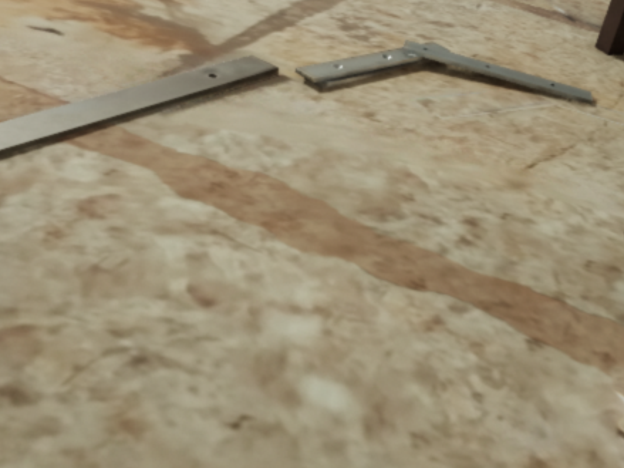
From the camera's viewpoint, is the silver perforated strip at (493,73) closer in than the spot at pixel (434,235)? No
Depth estimate for the spot at pixel (238,276), please. A rough figure will do. Don't use digits. Forty-eight centimetres
Looking at this photo, is the spot at pixel (303,332) or the spot at pixel (233,184) farther from where the picture was taken? The spot at pixel (233,184)
Which lies at the greater depth: the spot at pixel (122,113) or the spot at pixel (540,464)? The spot at pixel (122,113)
I want to know how far the spot at pixel (502,329) is from the camera. A rough figure will do. Don't use digits. Forty-eight centimetres
how far between the spot at pixel (238,276) and the spot at pixel (303,332)
A rough figure will do. Don't use digits. Six centimetres
If I drew a straight line from the spot at pixel (122,113) to the silver perforated strip at (493,73), how long would it be? A rough figure will do. Don't use digits. Thirty-six centimetres
